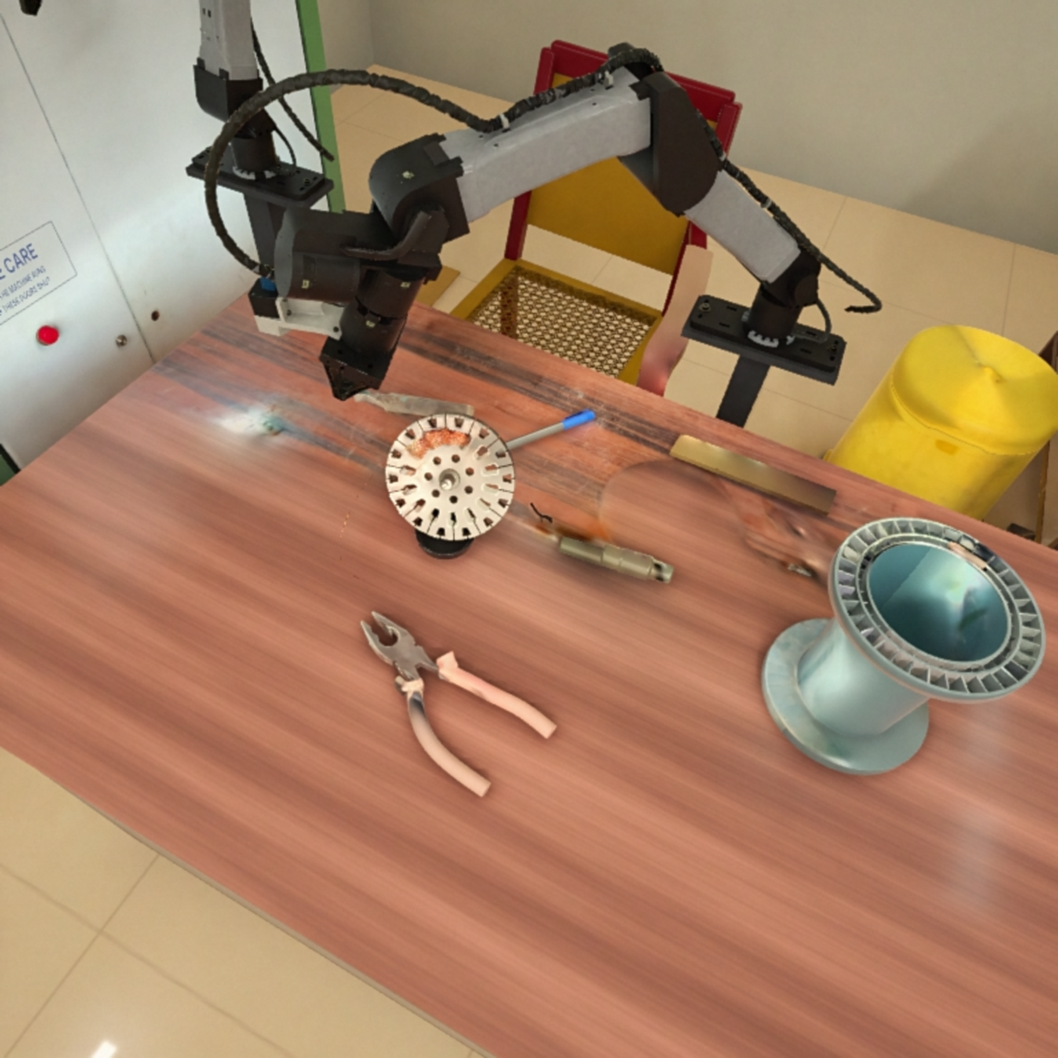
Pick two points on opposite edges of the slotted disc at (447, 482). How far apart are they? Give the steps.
Physical span ≈ 13.0 cm
Edges: (423, 531), (479, 419)
Span in the image = √((479 - 423)² + (531 - 419)²) = 125 px
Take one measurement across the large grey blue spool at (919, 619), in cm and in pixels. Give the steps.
Physical span ≈ 22.7 cm
Edges: (771, 716), (1007, 563)
Span in the image = √((1007 - 771)² + (716 - 563)²) = 281 px
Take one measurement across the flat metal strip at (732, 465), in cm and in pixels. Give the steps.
Physical span ≈ 18.6 cm
Edges: (675, 443), (831, 503)
Span in the image = √((831 - 675)² + (503 - 443)²) = 167 px
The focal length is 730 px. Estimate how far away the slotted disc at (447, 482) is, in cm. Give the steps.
Depth = focal length × physical span / span in the image = 730 × 13.0 / 125 = 75.9 cm
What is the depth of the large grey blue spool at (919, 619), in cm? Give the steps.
Depth = focal length × physical span / span in the image = 730 × 22.7 / 281 = 59.0 cm
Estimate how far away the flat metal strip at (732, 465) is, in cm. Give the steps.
Depth = focal length × physical span / span in the image = 730 × 18.6 / 167 = 81.3 cm
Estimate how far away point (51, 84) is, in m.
1.00
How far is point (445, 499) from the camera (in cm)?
73.0
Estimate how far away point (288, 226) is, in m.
0.60
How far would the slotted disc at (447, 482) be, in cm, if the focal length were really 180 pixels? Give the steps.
Depth = focal length × physical span / span in the image = 180 × 13.0 / 125 = 18.7 cm
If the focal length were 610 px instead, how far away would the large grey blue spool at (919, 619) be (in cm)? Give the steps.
Depth = focal length × physical span / span in the image = 610 × 22.7 / 281 = 49.3 cm
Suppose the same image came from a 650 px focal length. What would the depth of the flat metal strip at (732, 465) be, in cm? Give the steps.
Depth = focal length × physical span / span in the image = 650 × 18.6 / 167 = 72.4 cm
